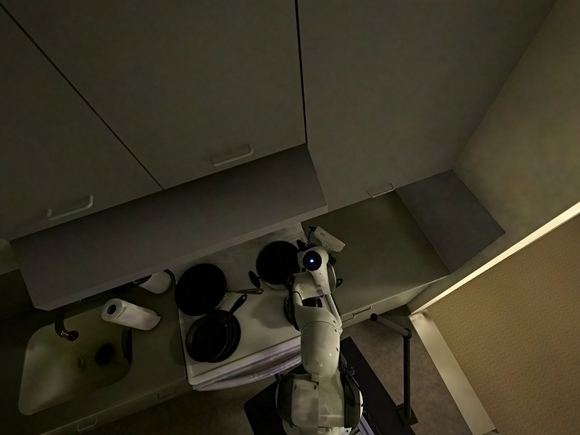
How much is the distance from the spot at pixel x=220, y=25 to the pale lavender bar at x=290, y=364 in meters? 1.31 meters
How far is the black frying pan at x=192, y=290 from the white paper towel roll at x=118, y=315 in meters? 0.37 meters
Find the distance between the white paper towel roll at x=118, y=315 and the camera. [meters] 1.13 meters
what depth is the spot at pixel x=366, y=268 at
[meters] 1.41 meters
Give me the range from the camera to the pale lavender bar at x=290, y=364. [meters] 1.28 meters
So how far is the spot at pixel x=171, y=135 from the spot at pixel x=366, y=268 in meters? 1.15 meters
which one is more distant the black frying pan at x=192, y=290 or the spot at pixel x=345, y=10 The black frying pan at x=192, y=290
